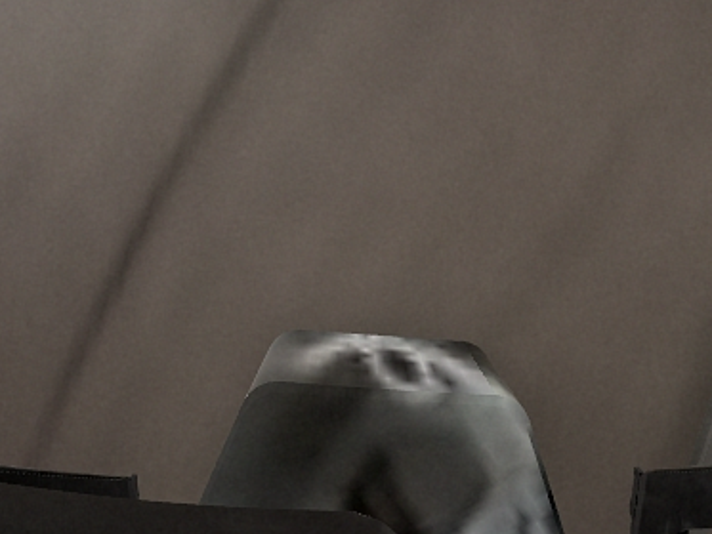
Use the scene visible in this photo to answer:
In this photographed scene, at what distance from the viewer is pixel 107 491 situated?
0.10 m

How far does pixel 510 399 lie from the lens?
0.297 feet

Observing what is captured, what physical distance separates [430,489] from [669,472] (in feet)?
0.13

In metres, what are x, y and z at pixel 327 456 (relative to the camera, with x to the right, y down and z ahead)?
(-0.004, 0.028, 0.091)

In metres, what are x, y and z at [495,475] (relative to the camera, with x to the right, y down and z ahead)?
(0.021, 0.032, 0.092)

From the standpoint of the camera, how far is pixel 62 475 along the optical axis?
82 millimetres

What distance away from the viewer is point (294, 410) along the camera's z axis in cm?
9.0

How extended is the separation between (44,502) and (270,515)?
0.046 ft

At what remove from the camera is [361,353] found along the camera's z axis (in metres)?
0.11

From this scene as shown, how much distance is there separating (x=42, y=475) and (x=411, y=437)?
0.05 metres

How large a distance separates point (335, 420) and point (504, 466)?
27 millimetres

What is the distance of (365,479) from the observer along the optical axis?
92 millimetres

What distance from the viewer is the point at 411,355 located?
0.11 meters

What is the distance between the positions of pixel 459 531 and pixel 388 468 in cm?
1.6

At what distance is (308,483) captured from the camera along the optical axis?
9.2cm

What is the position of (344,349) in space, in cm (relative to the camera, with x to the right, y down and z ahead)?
(-0.2, 1.4, 10.9)

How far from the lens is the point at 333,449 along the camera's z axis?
0.298ft
